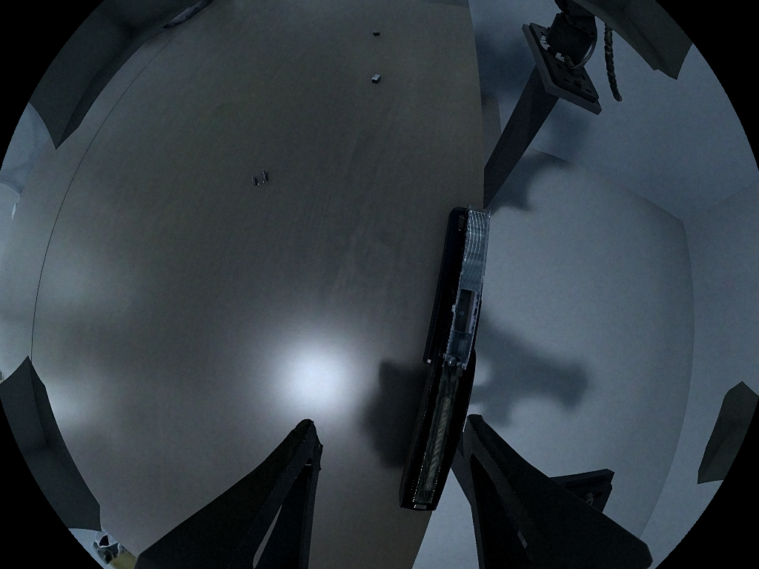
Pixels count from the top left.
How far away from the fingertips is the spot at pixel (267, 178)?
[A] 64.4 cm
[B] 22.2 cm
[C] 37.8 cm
B
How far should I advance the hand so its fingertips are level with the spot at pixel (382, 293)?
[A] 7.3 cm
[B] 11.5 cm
B
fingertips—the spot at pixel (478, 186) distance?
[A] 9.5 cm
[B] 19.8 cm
B
